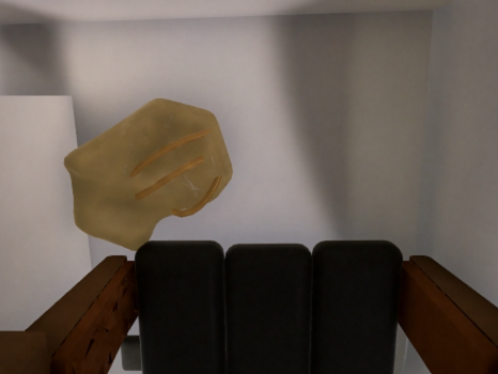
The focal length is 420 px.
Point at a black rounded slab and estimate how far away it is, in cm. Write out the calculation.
Location: (353, 280)
Edge pixels: (312, 311), (398, 313)
Apparent size = √((398 - 312)² + (313 - 311)²) = 86 px
Actual size ≈ 1.7 cm
Depth = focal length · actual size / apparent size = 420 · 1.7 / 86 = 8.3 cm
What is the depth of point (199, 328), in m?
0.085
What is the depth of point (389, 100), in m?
0.085
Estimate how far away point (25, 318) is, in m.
0.065
